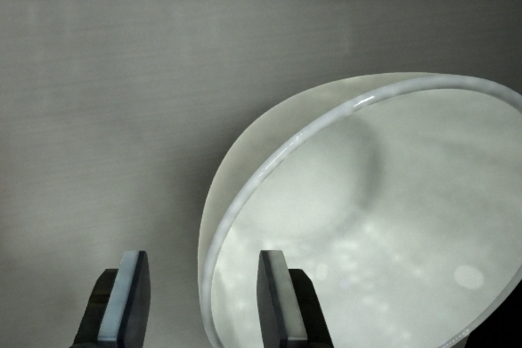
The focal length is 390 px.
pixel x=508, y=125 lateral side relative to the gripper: right
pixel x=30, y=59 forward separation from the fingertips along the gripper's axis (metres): 0.056
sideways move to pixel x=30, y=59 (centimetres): left by 6.5
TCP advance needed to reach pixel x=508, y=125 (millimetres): 23
